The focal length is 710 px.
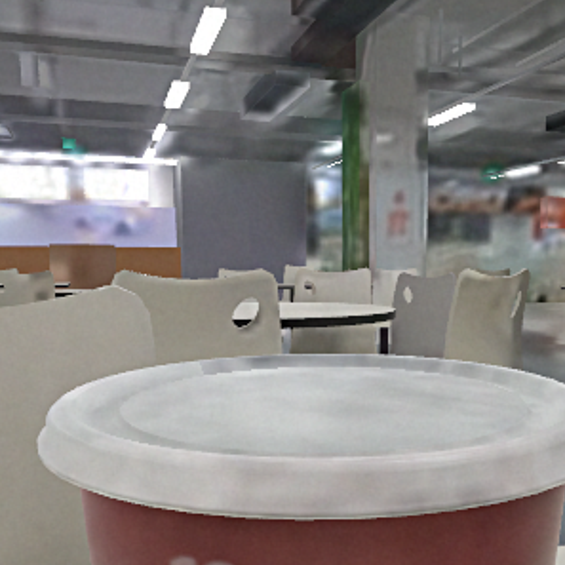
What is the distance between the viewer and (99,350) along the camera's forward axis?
59.4 centimetres

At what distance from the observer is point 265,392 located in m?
0.12

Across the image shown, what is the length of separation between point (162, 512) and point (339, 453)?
0.02 m

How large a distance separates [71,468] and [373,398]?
51 millimetres

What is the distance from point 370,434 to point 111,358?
1.722 ft

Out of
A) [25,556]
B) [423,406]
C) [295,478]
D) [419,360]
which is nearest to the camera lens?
[295,478]

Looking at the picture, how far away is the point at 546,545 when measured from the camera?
95 mm

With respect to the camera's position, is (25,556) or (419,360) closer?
(419,360)

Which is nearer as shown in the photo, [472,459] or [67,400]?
[472,459]

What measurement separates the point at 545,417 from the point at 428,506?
4.1 cm

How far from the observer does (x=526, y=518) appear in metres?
0.09

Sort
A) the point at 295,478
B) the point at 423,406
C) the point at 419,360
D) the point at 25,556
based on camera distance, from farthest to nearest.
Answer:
1. the point at 25,556
2. the point at 419,360
3. the point at 423,406
4. the point at 295,478

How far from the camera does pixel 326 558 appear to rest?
80mm

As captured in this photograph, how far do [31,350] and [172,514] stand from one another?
52.6 centimetres

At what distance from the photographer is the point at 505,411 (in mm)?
107

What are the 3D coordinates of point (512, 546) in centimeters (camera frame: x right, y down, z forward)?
(3.0, 3.5, 8.8)

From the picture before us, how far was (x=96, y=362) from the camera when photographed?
1.941 feet

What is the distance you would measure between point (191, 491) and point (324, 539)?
0.02 metres

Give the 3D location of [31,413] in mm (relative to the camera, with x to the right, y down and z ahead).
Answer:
(-196, 105, 570)

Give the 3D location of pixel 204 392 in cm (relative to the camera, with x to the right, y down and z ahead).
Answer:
(-1.4, 2.0, 12.6)

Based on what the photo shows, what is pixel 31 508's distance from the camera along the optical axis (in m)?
0.56

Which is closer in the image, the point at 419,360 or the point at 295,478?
the point at 295,478

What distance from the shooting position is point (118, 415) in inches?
4.36
